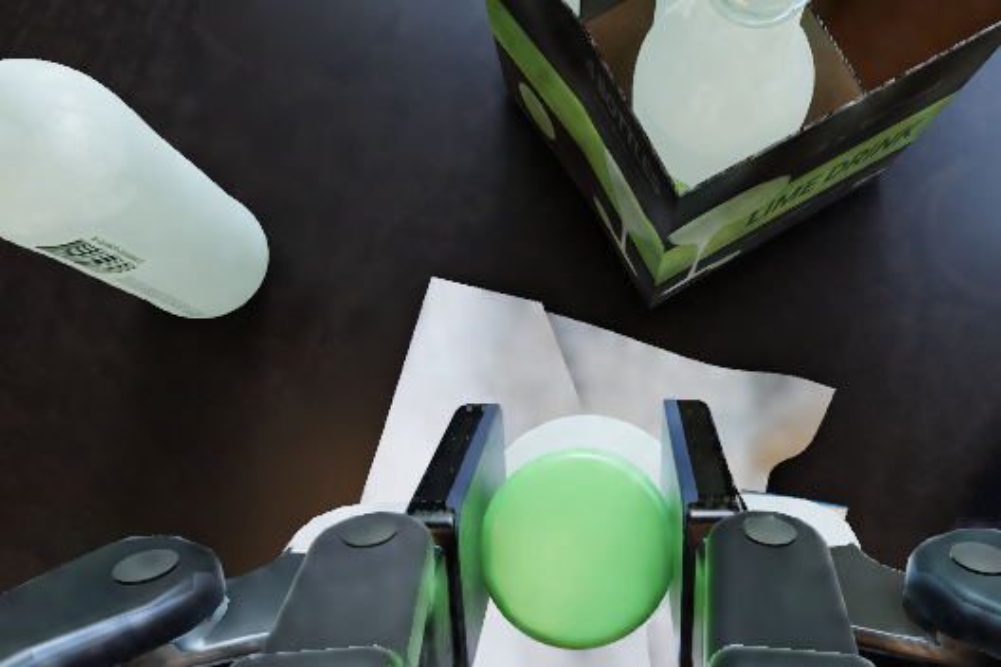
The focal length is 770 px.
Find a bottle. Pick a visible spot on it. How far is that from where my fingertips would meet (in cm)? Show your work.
Where the fingertips would meet: pixel (582, 462), depth ≈ 12.1 cm
Bottle: pixel (131, 234), depth ≈ 21.7 cm
Forward = object depth − fingertip depth = 21.7 − 12.1 = 9.6 cm
Right of the fingertips ≈ -13.1 cm
Down from the fingertips ≈ -5.4 cm
Total distance = √(forward² + right² + down²) = √(9.6² + (-13.1)² + (-5.4)²) = 17.1 cm
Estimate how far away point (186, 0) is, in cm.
31.5
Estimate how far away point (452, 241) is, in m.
0.301
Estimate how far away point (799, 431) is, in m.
0.268
